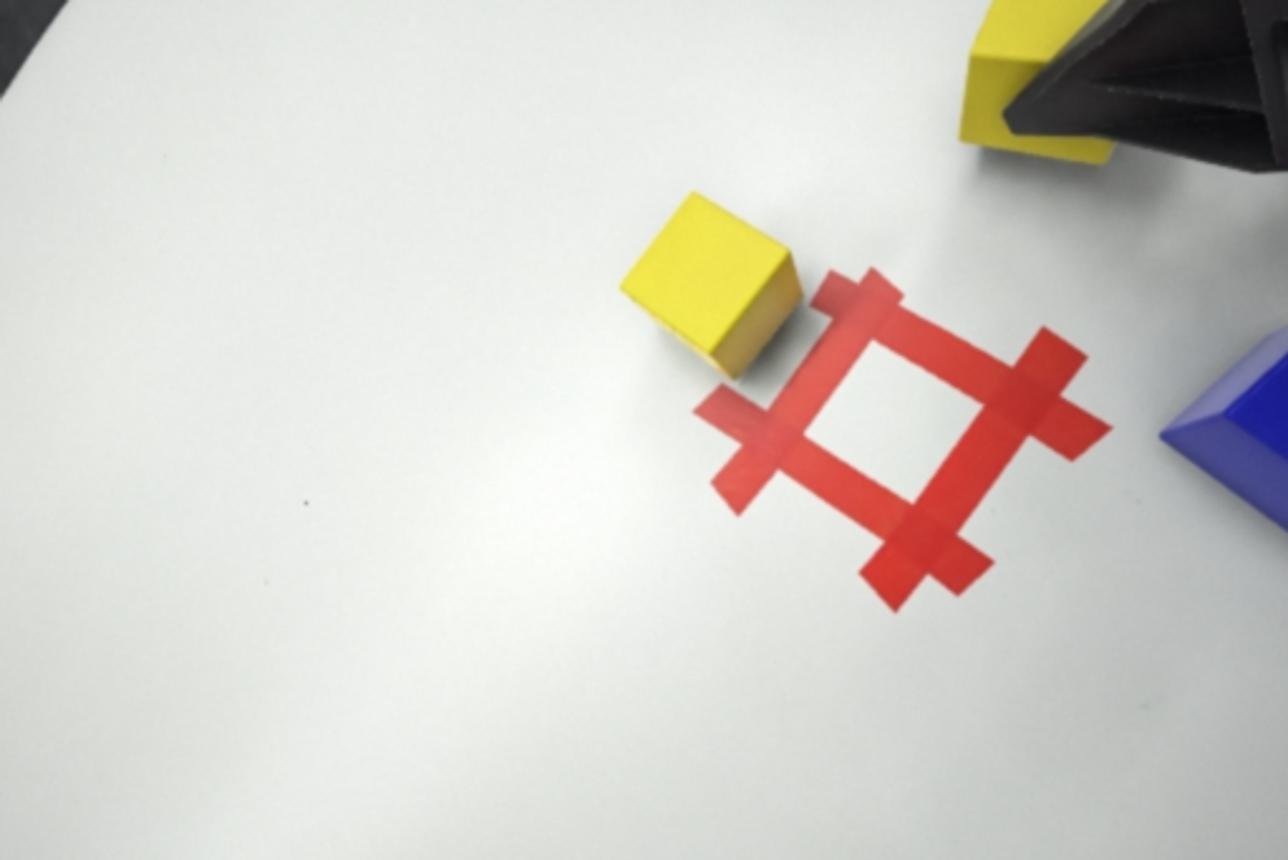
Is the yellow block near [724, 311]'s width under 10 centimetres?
Yes.
